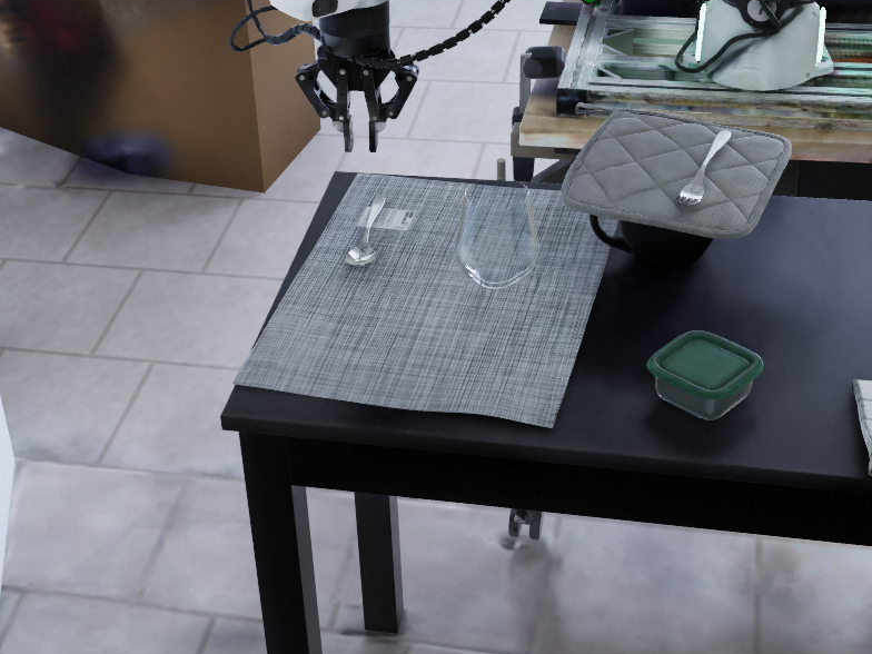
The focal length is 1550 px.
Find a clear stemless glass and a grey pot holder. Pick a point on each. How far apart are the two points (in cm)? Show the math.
Clear stemless glass: at (488, 207), depth ≈ 169.6 cm
Grey pot holder: at (655, 165), depth ≈ 164.5 cm
Gap across the image ≈ 17.6 cm
Depth gap = 169.6 - 164.5 = 5.1 cm
Straight-line distance = √(gap across the image² + depth gap²) = √(17.6² + 5.1²) = 18.3 cm
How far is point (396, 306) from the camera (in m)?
1.68
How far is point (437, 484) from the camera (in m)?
1.54
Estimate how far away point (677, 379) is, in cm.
147.1
